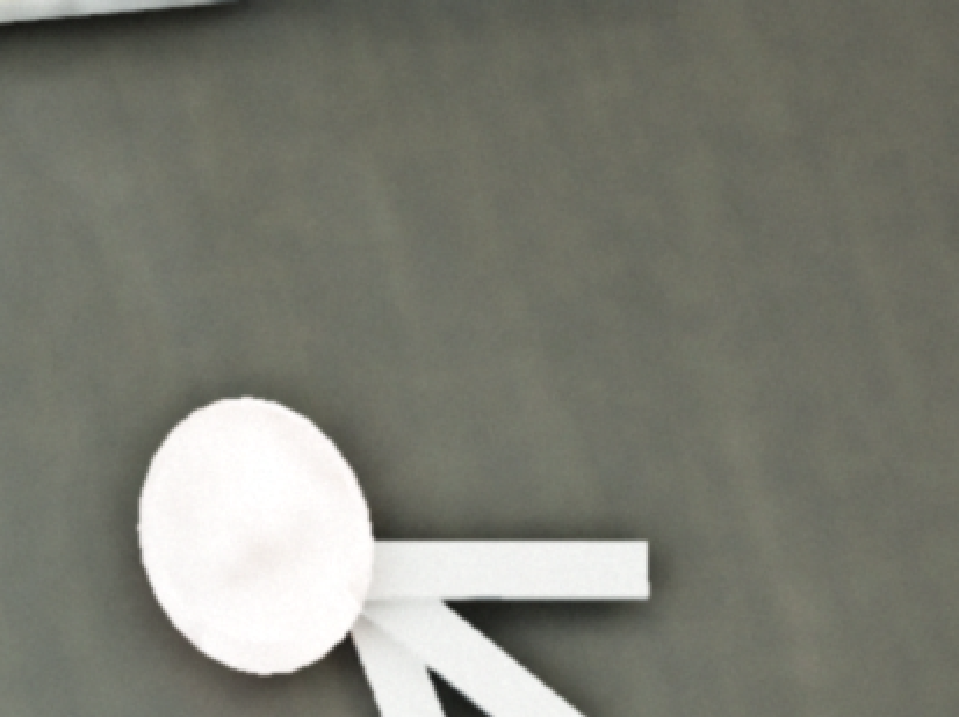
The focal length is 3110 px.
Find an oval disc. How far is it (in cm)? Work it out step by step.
Location: (238, 567)
Edge pixels: (142, 546), (580, 712)
Size in the image = sqrt((580 - 142)**2 + (712 - 546)**2) = 468 px
Actual size ~ 9.8 cm
Distance = focal length * actual size / size in the image = 3110 * 9.8 / 468 = 65.1 cm
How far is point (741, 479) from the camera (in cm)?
66.4
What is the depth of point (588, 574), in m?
0.65
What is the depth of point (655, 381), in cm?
66.9
